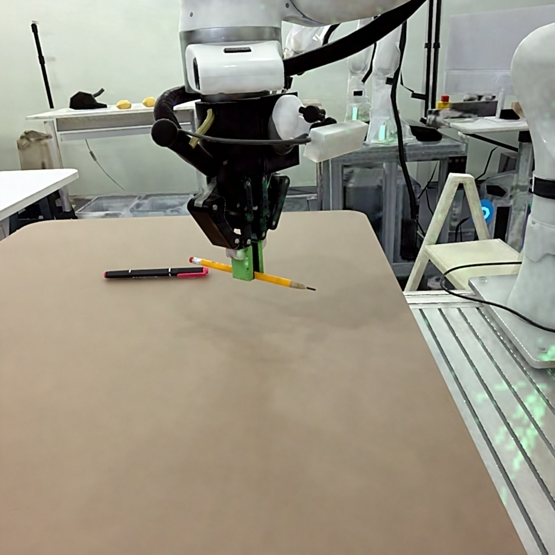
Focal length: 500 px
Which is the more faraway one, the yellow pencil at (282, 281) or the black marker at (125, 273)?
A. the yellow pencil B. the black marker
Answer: B.
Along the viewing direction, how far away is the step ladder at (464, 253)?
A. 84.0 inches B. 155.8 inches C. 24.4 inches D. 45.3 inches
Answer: D.
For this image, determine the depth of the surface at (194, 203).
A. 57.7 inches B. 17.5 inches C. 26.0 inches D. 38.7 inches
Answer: B.
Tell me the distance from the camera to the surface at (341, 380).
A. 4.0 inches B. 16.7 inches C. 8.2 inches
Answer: B.
